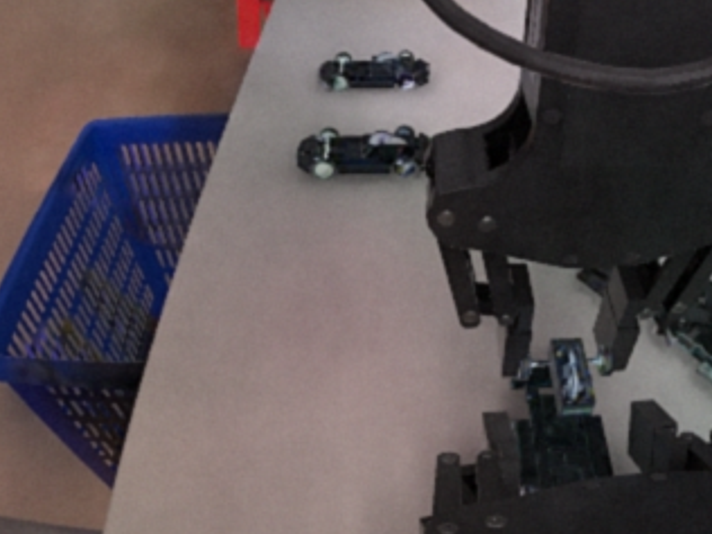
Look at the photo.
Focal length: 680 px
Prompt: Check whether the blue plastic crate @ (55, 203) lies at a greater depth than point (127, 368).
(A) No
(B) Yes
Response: (B) Yes

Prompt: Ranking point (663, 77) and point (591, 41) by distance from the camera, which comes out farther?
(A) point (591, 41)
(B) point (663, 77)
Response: (A) point (591, 41)

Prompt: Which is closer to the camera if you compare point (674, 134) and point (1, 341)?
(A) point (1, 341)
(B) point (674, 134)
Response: (B) point (674, 134)

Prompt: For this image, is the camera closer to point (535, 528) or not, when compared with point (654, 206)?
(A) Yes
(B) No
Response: (A) Yes

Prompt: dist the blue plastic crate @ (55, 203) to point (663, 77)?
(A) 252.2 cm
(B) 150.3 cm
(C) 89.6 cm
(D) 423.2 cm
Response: (C) 89.6 cm

